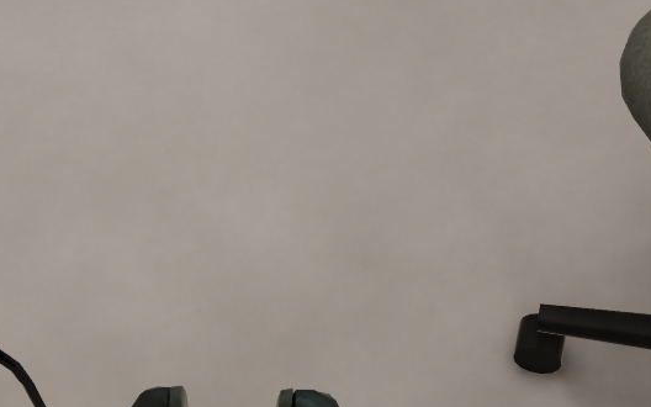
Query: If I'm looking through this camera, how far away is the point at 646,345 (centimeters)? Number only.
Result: 116.4
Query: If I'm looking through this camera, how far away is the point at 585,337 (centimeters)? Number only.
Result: 118.3
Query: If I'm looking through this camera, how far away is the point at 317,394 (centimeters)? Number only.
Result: 8.6
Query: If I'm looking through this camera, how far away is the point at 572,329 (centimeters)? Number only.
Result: 118.1
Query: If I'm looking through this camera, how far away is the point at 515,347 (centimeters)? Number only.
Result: 123.4
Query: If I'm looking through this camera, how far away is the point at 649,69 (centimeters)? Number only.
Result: 89.6
